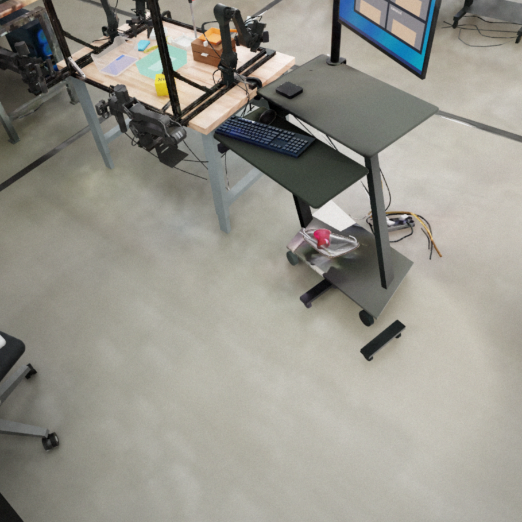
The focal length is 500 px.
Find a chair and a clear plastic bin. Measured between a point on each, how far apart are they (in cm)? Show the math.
Chair: at (17, 343), depth ≈ 209.3 cm
Clear plastic bin: at (121, 47), depth ≈ 298.8 cm
Gap in the image plane ≈ 160.3 cm
Depth gap = 298.8 − 209.3 = 89.5 cm
Total distance = √(gap in the image plane² + depth gap²) = √(160.3² + 89.5²) = 183.6 cm
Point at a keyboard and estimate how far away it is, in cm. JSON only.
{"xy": [282, 142], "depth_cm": 222.6}
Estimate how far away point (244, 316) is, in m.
2.718
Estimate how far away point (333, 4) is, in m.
2.252
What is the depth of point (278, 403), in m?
2.381
